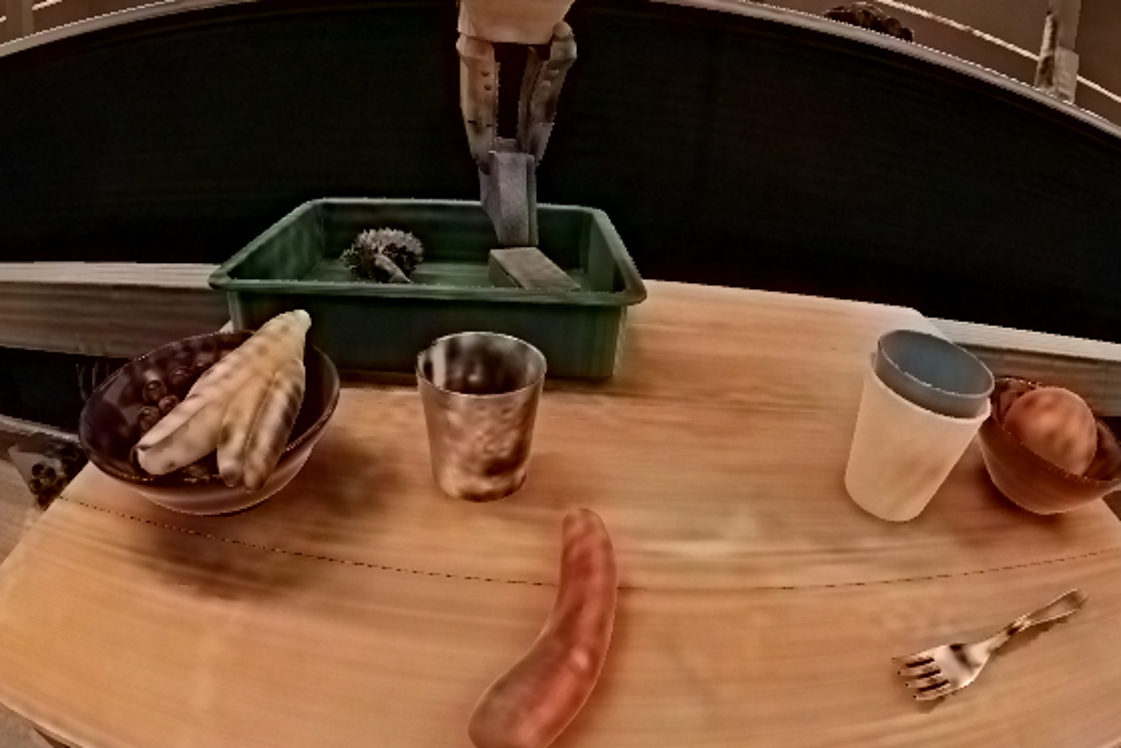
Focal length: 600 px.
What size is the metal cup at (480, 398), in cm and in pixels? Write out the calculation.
Physical span ≈ 10.1 cm
Endpoints: (480, 332), (480, 502)
Span in pixels = 502 - 332 = 170 px
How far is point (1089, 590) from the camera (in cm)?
24.7
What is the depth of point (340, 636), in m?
0.249
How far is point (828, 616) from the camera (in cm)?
26.4
